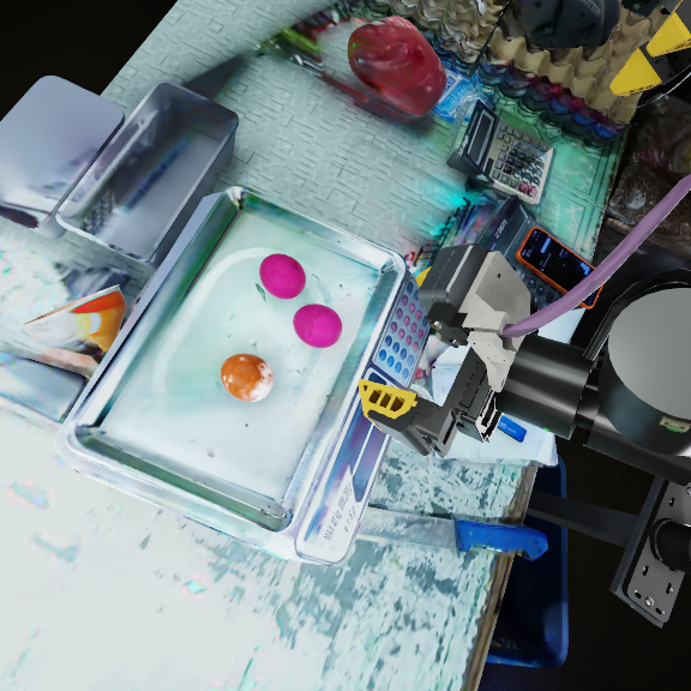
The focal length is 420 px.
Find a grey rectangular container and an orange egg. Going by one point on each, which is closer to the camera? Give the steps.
Grey rectangular container: pixel (128, 181), depth ~ 64.0 cm
Orange egg: pixel (253, 372), depth ~ 38.2 cm
Compare the depths: 38.2 < 64.0
Closer: orange egg
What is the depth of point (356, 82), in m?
0.778
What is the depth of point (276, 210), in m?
0.461
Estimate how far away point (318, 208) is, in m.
0.695
